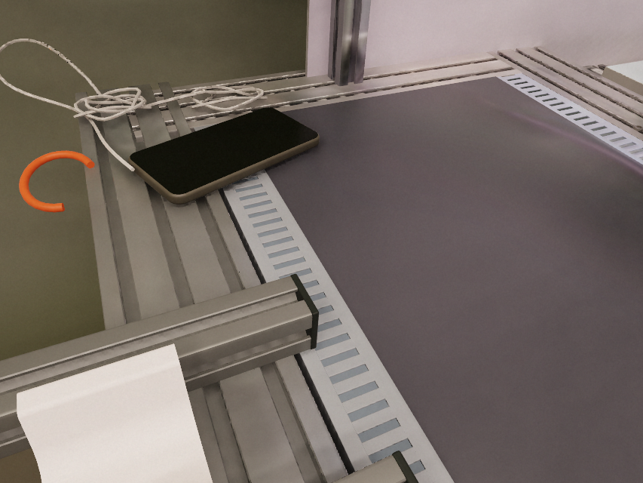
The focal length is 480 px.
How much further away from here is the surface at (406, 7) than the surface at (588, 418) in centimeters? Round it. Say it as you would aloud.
Twenty-nine centimetres

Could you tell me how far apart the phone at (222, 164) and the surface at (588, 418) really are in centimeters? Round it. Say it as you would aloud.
Twenty-nine centimetres

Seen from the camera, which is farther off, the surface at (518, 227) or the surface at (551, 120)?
The surface at (551, 120)

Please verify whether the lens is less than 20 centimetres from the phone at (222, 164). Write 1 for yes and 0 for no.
0

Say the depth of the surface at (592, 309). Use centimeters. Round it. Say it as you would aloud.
Twenty-nine centimetres

